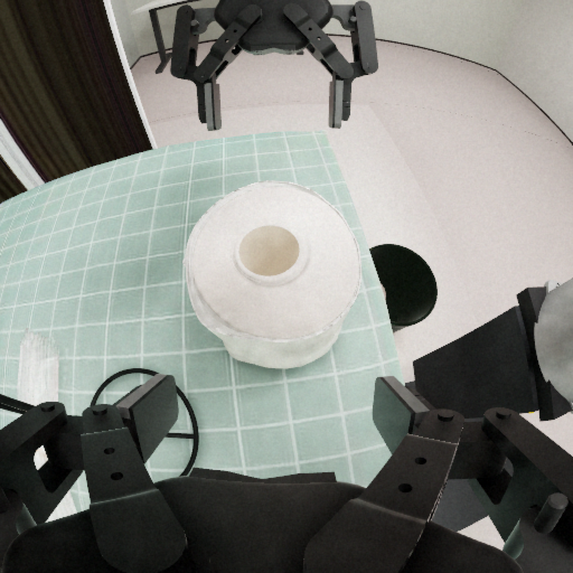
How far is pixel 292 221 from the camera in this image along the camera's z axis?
0.654 feet

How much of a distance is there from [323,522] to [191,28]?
0.26m

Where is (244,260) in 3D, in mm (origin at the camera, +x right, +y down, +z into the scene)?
(-32, -20, 211)

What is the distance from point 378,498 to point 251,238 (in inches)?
7.33

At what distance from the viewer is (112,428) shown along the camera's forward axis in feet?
0.19

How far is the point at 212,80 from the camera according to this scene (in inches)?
6.35

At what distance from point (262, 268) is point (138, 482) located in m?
0.22

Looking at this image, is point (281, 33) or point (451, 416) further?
point (281, 33)

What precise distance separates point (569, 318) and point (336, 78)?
0.34 m

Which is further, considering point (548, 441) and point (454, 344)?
point (454, 344)

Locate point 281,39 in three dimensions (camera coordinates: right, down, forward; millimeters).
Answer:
(-3, -168, 142)

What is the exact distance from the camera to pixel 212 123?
179 millimetres

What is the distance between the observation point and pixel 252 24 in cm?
12.9

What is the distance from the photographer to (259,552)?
0.03 m

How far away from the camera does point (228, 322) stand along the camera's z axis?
16.7cm

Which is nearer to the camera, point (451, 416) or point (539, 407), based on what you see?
point (451, 416)

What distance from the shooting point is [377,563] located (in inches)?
0.79

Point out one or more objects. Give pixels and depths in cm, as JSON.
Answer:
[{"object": "black toilet paper holder", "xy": [184, 397], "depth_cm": 23.7}, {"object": "white toilet paper roll", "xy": [266, 287], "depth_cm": 17.7}]
